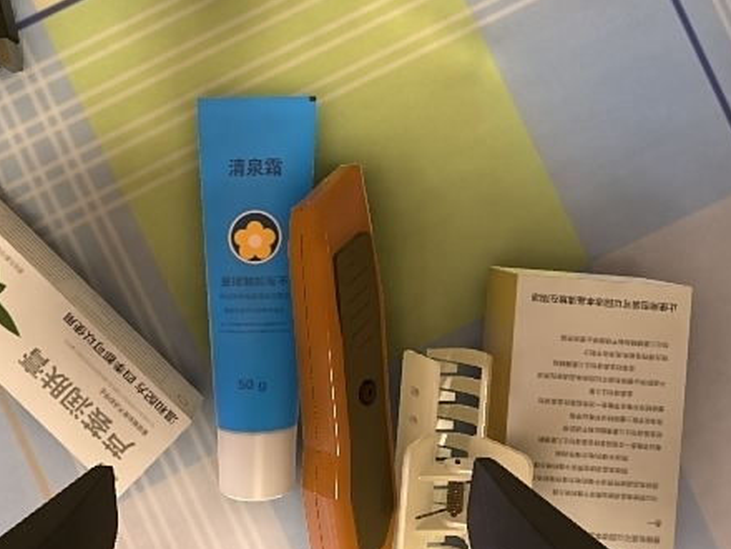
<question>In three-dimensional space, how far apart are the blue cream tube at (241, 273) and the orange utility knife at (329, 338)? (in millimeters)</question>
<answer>40 millimeters</answer>
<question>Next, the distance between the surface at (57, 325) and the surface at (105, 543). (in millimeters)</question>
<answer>121 millimeters</answer>
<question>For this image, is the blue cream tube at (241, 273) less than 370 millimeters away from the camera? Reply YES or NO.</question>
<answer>YES</answer>
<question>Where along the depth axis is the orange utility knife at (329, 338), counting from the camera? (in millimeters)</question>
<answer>208 millimeters</answer>
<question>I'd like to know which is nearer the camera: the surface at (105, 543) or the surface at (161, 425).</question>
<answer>the surface at (105, 543)</answer>
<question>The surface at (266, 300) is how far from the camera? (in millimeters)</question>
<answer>218 millimeters</answer>
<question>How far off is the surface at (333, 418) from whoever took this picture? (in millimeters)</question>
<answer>211 millimeters</answer>
